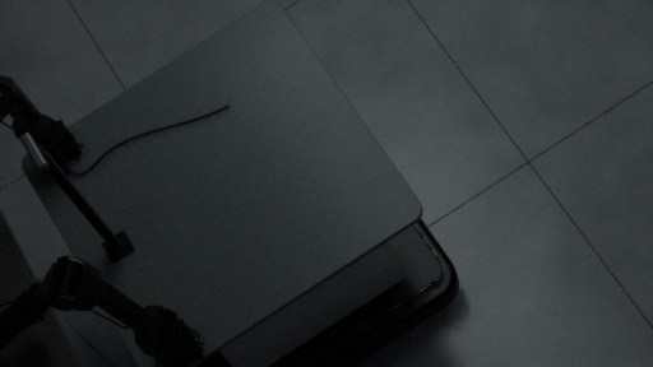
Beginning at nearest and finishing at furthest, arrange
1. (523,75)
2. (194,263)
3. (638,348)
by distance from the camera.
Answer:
(194,263) < (638,348) < (523,75)

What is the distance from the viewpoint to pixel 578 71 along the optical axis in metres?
5.033

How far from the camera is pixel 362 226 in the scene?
13.583 ft

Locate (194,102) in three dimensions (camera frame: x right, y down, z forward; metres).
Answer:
(-0.308, -0.189, 4.348)

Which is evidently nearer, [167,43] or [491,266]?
[491,266]

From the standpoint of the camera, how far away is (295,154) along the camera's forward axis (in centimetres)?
424.3

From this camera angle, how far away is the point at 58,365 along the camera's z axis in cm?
406.7

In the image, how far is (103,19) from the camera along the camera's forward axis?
539.7cm

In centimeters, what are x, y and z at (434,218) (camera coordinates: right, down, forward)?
(28.6, 9.3, 494.8)

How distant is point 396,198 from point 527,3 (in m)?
1.196

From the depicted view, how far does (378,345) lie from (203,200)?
0.750 m

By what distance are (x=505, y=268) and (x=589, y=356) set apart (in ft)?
1.065

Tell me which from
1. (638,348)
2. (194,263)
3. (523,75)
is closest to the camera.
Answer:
(194,263)

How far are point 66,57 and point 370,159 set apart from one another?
1476mm

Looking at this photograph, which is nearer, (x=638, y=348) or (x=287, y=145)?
(x=287, y=145)

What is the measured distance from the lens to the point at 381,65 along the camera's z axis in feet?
16.924

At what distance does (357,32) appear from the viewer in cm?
521.5

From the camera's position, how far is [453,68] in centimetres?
511.2

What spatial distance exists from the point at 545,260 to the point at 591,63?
58.0cm

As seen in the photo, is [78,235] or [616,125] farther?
[616,125]

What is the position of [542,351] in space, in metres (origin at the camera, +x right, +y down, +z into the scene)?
(0.550, 0.426, 4.745)

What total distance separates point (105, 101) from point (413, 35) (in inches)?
35.22

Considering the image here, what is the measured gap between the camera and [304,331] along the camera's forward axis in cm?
463.6
